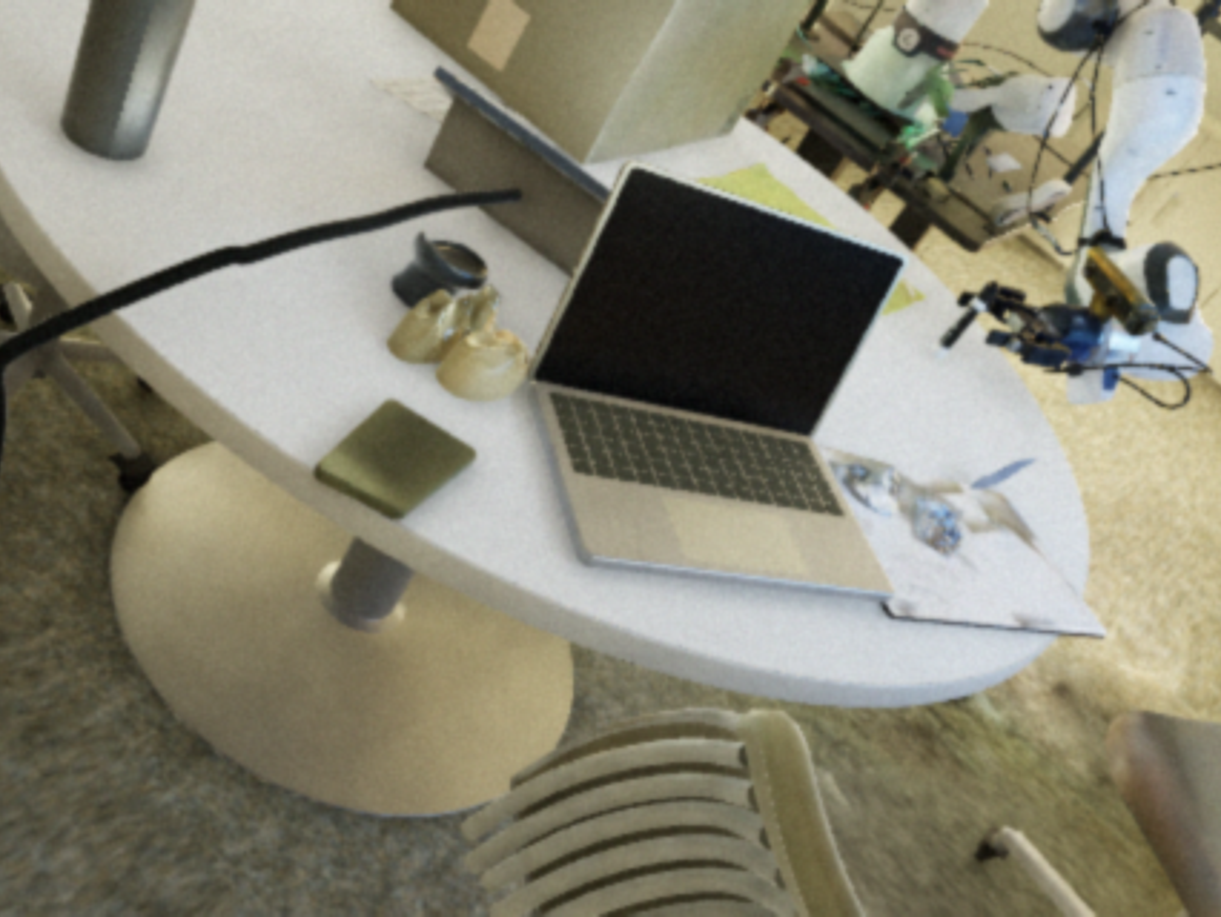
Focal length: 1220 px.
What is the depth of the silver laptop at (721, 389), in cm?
105.6
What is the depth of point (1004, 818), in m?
2.14
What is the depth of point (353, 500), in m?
0.85
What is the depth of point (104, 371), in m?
1.93
